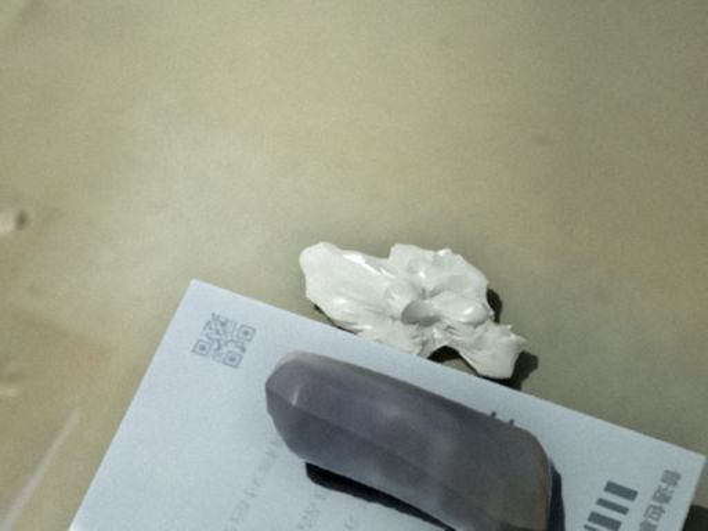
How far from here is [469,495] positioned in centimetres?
56.3

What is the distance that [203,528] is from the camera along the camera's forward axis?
0.58m

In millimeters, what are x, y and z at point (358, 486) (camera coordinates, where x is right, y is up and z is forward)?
(1, -48, 583)

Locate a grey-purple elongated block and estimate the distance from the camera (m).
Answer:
(505,469), 0.569 m

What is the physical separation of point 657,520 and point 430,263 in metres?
0.09

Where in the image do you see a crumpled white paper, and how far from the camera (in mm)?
(443,289), 629 mm

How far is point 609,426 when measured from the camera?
0.59 m

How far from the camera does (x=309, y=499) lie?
581mm

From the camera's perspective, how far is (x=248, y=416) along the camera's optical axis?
0.59m

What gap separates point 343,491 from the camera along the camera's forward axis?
58.3cm

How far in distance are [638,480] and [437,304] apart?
0.07 meters

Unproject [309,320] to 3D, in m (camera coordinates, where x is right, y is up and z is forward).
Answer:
(-0.010, -0.012, 0.605)

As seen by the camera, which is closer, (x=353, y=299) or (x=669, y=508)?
(x=669, y=508)

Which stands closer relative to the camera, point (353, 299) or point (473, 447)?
point (473, 447)

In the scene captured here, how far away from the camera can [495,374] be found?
62.1 centimetres

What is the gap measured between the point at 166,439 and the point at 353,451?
0.05 m

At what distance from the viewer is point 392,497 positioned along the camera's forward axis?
582 millimetres

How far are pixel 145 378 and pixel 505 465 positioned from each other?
3.32 inches
